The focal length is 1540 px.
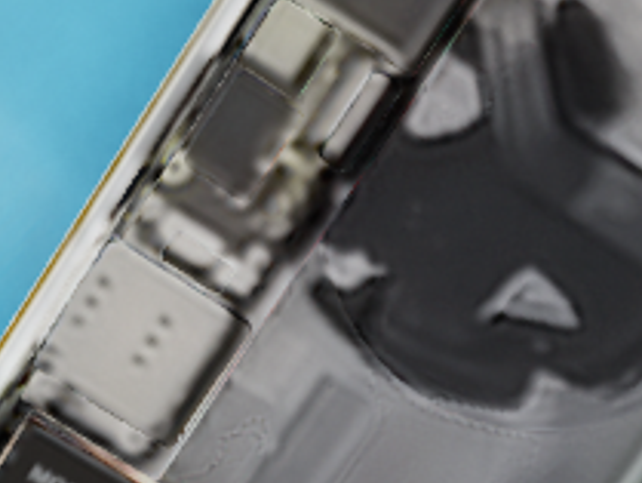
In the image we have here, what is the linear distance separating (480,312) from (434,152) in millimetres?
18

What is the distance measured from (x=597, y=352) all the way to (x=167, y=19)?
2.27 inches

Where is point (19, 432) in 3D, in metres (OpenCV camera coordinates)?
(-0.032, 0.020, 0.161)

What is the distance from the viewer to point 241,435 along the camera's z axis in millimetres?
167

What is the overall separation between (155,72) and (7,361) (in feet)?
0.110

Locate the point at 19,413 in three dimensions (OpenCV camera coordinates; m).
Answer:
(-0.032, 0.019, 0.164)

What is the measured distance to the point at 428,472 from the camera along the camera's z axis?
6.67 inches

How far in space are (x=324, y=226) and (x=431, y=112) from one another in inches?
0.63

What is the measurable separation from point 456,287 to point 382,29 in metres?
0.029

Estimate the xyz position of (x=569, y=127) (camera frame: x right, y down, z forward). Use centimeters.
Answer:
(2.6, -1.2, 16.3)

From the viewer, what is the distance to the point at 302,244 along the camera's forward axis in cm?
16.1

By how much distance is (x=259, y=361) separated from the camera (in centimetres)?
16.5

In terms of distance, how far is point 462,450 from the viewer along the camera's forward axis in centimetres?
16.9

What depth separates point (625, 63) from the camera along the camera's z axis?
16.2 cm

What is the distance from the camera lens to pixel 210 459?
16.7 cm

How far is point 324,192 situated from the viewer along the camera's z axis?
16.0 cm

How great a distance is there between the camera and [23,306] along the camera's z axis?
157mm
